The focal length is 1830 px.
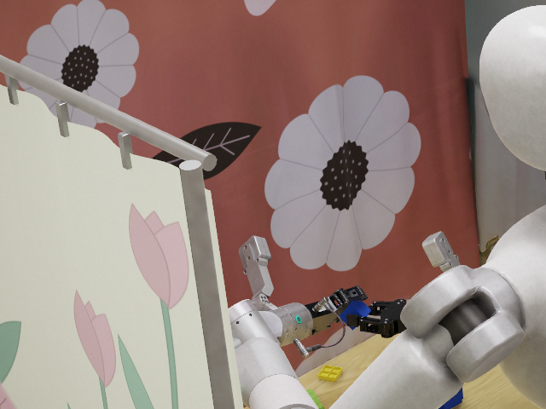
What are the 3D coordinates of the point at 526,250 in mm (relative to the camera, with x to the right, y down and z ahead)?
(315, 58, 2273)

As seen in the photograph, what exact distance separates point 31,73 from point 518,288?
0.65 m

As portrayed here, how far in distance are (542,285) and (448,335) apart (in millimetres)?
133

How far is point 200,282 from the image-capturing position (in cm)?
184.4

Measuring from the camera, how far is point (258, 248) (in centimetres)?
275.0

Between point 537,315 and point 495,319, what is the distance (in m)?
0.08

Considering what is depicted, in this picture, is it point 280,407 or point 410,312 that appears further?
point 280,407

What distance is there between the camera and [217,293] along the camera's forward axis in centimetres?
185.8

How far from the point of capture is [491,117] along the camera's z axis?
7.490 feet

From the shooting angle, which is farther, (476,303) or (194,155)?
(476,303)

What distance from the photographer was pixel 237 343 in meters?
2.62

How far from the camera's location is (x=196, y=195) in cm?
179.7

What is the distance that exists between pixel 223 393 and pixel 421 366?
0.39 m

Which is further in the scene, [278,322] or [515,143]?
[278,322]

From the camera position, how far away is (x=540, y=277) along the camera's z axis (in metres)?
2.25

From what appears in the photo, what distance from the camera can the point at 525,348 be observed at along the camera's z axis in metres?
2.30

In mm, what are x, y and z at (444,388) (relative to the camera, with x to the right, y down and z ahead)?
(209, 225, 2233)

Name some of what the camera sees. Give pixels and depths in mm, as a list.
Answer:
- yellow square plate (328,372): 3037 mm
